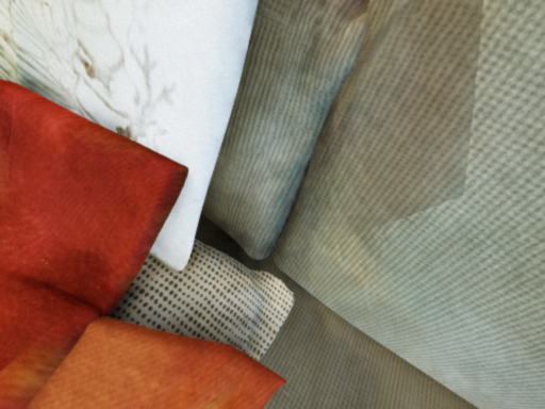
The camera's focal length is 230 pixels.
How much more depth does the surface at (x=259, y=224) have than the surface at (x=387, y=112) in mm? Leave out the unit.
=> 155
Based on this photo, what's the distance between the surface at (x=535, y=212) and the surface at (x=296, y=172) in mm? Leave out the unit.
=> 234
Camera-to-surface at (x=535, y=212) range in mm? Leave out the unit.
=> 171
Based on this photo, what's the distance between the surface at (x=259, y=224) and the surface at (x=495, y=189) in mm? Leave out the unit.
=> 272
